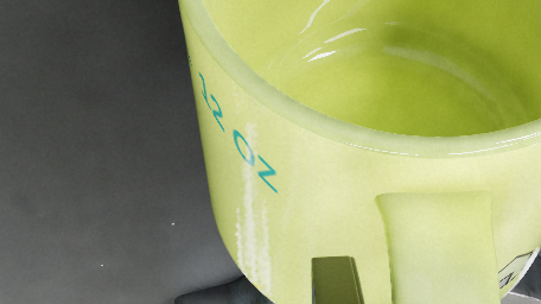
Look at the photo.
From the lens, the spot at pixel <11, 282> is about 430 millimeters away.
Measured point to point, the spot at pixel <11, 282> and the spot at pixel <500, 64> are 247 millimeters apart.
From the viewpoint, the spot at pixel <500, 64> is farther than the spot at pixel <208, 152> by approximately 46 millimeters.
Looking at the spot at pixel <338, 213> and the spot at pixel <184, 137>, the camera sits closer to the spot at pixel <338, 213>.
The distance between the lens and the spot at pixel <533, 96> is 254 millimeters.
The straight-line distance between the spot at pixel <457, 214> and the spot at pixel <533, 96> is 94 millimeters.
